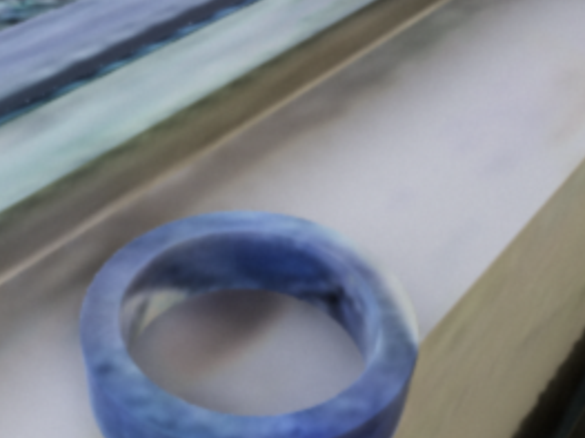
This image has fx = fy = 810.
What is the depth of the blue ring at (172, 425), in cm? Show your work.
Actual span ≈ 9.6 cm
Edges: (82, 360), (418, 360)
Span in the image = 418 − 82 = 336 px
Depth = focal length × actual span ÷ span in the image = 810 × 9.6 ÷ 336 = 23.1 cm
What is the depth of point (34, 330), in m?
0.273
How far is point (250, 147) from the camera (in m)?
0.362
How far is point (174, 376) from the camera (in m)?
0.259
